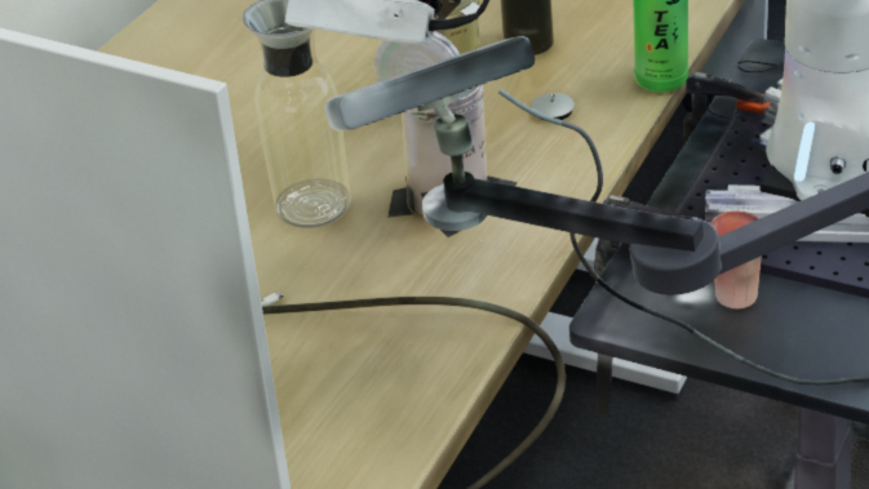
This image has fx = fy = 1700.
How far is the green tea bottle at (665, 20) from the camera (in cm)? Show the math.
Real span ≈ 6.4 cm
Edges: (633, 20), (687, 20)
Apparent span = 687 − 633 = 54 px
Distance = focal length × real span / apparent span = 1700 × 6.4 / 54 = 201.5 cm
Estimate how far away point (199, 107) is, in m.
1.11
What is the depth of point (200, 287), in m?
1.20
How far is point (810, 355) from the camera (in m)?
1.66
